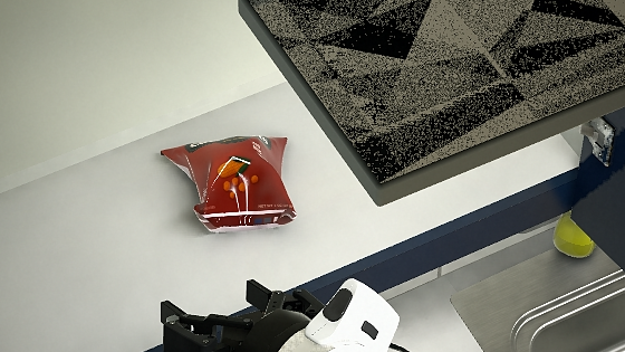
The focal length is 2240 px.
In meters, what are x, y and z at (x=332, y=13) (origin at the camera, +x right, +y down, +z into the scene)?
(0.008, -0.070, 0.972)

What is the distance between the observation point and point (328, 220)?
2.32m

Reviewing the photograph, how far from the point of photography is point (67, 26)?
2.04 m

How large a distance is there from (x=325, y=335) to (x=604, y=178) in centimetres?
54.0

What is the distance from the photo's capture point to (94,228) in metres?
2.31

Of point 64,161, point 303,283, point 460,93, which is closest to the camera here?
point 460,93

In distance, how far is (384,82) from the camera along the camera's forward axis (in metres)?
0.95

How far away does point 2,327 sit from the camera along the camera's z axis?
2230 millimetres

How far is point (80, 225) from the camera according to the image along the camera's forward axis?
2.31m

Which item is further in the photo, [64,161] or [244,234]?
[244,234]

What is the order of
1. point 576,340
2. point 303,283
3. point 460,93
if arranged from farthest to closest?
point 576,340, point 303,283, point 460,93

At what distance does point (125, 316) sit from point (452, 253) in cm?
36.5

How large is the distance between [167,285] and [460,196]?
1.065ft

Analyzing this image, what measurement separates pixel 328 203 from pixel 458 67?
1.39m

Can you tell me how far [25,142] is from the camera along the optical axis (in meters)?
1.96

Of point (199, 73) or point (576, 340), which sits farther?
point (576, 340)

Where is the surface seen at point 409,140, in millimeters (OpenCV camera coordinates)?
(40, -15, 927)

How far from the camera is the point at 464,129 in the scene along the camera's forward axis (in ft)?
3.06

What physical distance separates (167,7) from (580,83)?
1.15 metres

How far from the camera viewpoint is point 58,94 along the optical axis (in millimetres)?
1991

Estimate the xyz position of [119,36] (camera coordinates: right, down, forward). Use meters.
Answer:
(-0.175, -0.127, 2.037)

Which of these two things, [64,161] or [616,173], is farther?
[616,173]

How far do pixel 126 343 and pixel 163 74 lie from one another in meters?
0.34
